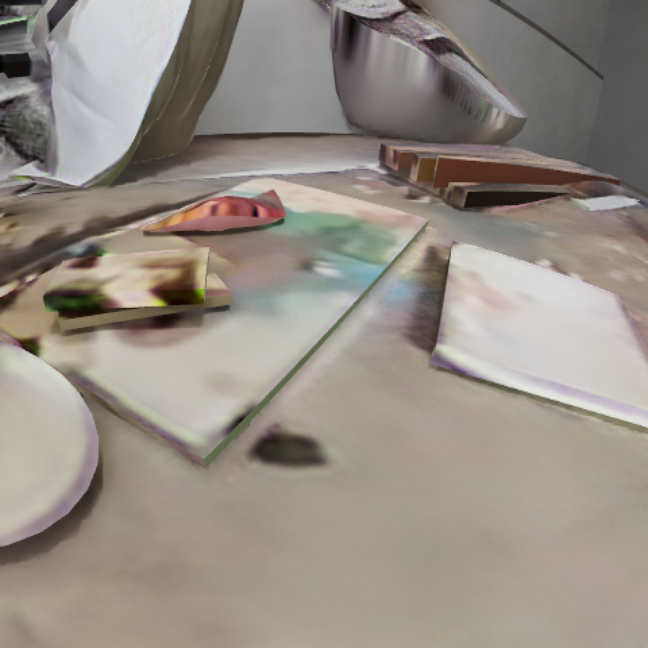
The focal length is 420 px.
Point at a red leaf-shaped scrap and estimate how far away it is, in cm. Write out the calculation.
Location: (258, 213)
Edge pixels: (209, 198), (214, 230)
Apparent size = sqrt((214 - 209)^2 + (230 - 198)^2) = 32 px
Real size: about 3.3 cm
Depth = focal length * real size / apparent size = 420 * 3.3 / 32 = 43.3 cm
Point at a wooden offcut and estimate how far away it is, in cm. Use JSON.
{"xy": [142, 284], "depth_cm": 26.7}
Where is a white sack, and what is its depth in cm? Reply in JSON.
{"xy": [112, 110], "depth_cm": 53.0}
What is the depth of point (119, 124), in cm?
54.0
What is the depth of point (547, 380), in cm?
25.1
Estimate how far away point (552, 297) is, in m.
0.357
